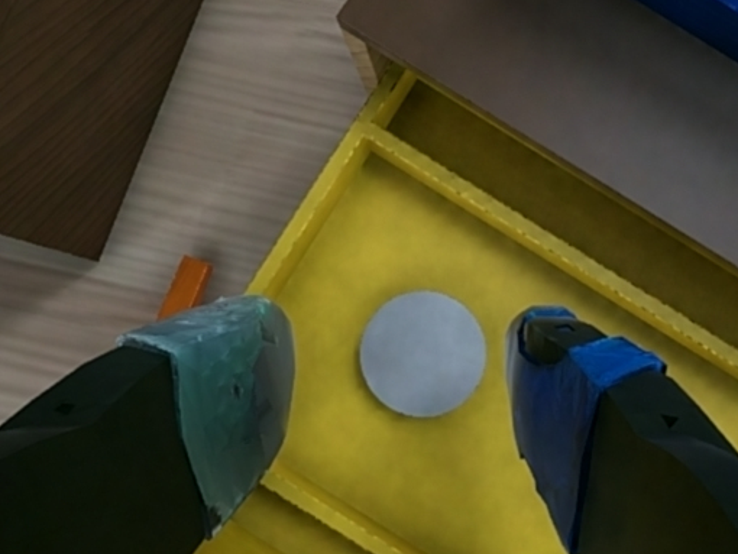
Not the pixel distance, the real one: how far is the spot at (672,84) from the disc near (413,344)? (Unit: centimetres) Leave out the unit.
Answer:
6
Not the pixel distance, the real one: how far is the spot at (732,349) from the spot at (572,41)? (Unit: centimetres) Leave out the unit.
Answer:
6
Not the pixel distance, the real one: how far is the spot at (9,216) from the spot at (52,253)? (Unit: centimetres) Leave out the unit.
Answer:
5
